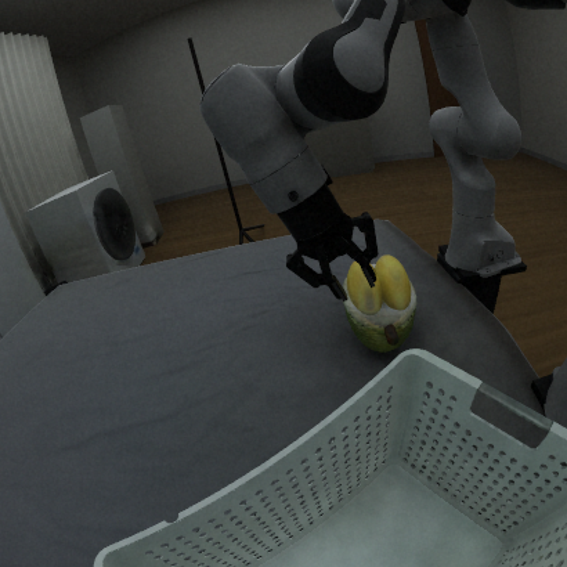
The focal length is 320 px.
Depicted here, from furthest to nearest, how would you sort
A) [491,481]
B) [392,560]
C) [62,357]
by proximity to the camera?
[62,357] → [392,560] → [491,481]

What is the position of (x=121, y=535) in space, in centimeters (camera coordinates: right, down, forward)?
(-22.8, 38.0, 31.9)

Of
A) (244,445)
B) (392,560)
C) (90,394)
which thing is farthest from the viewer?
(90,394)

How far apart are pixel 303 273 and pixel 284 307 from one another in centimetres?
32.8

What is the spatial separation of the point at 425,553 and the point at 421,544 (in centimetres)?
1.5

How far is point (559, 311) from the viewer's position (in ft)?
3.834

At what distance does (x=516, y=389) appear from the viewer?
1.372 feet

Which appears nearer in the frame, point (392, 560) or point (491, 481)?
point (491, 481)

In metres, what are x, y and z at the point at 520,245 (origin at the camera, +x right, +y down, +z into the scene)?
(1.610, -0.240, 1.716)

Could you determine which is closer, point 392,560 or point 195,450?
point 392,560

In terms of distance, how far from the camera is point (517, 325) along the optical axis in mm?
1193

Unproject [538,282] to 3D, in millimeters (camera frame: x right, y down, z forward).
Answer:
(1441, 7, 1382)

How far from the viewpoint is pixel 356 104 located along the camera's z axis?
0.877ft

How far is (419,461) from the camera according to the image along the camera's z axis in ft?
1.102

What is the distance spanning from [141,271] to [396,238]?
96.4cm

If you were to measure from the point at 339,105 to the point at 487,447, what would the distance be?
0.362 m

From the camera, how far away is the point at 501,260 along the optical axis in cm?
68.5

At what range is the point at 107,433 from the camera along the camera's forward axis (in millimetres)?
492

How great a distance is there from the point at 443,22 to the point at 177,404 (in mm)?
907

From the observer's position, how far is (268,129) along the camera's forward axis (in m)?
0.314

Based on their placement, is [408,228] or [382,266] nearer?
[382,266]

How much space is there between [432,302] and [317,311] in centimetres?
26.5

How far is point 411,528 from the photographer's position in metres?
0.292
